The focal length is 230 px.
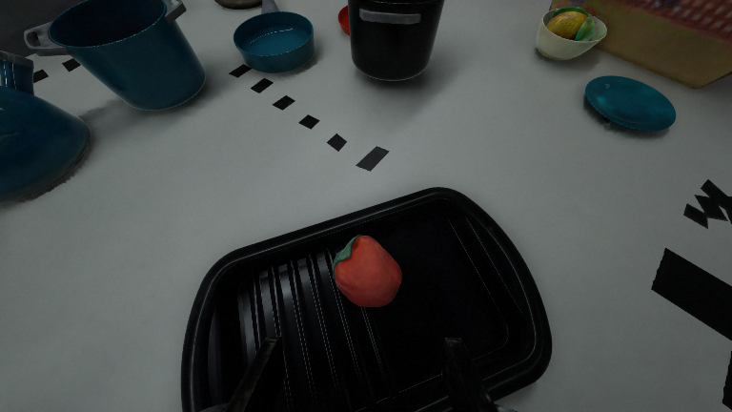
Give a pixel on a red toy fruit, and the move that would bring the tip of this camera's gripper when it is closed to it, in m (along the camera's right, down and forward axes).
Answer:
(356, 262), offset (-0.005, -0.026, 0.047)

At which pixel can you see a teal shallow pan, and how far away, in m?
(254,37), 0.355 m

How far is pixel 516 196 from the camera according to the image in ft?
0.77

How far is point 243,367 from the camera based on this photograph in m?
0.17

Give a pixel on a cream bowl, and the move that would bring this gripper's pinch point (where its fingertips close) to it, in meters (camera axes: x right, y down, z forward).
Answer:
[563,48], offset (0.269, -0.279, 0.196)

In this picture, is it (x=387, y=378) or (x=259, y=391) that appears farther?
(x=387, y=378)

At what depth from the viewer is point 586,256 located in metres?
0.21

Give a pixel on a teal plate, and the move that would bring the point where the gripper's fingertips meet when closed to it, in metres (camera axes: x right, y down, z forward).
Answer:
(625, 94), offset (0.342, -0.211, 0.186)

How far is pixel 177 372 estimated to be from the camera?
172 millimetres

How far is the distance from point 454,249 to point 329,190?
0.14m

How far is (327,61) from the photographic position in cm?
33.7

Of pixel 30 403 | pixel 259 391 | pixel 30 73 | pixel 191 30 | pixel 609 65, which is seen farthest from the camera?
pixel 191 30

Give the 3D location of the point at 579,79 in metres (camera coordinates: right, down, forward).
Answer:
(0.300, -0.177, 0.317)

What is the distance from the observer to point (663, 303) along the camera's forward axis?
0.19m

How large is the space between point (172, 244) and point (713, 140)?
610 millimetres

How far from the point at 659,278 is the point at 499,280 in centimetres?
15.4

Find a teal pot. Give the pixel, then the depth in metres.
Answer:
(110, 31), 0.282 metres

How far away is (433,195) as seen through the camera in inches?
7.92

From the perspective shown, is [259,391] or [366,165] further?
[366,165]

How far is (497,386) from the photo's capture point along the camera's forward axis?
0.466 feet

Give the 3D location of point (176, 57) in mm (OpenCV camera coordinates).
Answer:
(-222, -174, 265)

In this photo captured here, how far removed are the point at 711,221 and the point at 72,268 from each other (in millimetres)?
610
